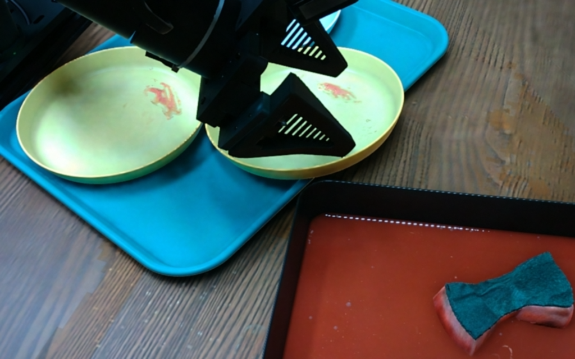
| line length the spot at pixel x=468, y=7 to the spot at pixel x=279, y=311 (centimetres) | 46 |
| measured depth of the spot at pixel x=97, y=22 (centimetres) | 41 |
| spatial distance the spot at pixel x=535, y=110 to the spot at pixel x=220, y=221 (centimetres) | 32 |
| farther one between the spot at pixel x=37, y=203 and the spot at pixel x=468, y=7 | spot at pixel x=468, y=7 |
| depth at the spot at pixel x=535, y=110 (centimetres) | 65 |
